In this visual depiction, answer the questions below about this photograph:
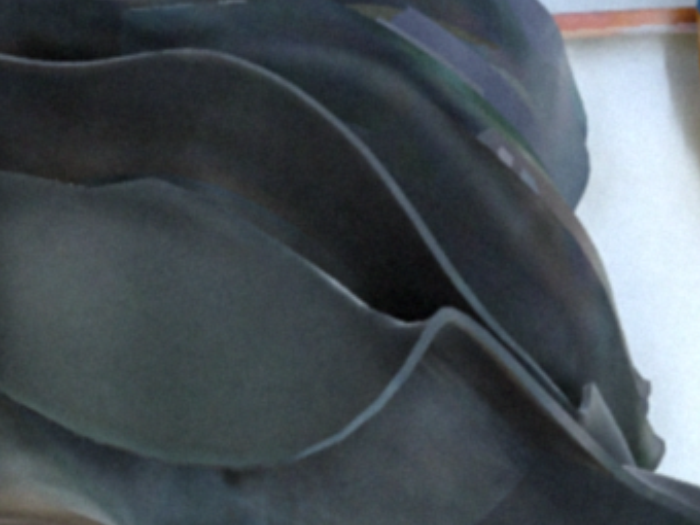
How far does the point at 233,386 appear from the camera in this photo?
0.690 ft

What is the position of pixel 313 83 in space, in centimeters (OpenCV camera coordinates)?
(-0.5, -2.5, 25.8)

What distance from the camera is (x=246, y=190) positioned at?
24.0 cm

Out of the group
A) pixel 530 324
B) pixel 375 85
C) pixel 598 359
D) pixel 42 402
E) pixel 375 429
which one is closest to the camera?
pixel 42 402

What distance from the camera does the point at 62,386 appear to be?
0.208m

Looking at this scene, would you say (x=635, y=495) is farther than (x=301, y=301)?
Yes

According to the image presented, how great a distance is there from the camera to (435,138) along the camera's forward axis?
0.898 ft

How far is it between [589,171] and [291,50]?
0.158m

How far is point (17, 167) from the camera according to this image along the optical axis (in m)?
0.247

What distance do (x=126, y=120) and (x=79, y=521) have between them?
0.177ft

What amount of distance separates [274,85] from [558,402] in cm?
6.0

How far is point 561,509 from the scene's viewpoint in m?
0.256

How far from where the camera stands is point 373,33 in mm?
265

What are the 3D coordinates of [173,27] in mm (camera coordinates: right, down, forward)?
(-23, -31, 240)

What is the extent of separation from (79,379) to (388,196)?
49 millimetres

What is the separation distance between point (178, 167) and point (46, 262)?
0.031 meters

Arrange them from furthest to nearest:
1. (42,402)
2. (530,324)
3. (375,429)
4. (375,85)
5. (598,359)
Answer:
(598,359) > (530,324) > (375,85) > (375,429) > (42,402)

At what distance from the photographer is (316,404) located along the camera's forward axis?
0.210 meters

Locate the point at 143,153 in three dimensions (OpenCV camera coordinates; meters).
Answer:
(-0.027, -0.014, 0.237)

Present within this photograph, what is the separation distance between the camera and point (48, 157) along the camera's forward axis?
0.242 m

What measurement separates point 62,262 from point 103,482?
0.088ft

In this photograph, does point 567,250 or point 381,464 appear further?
point 567,250
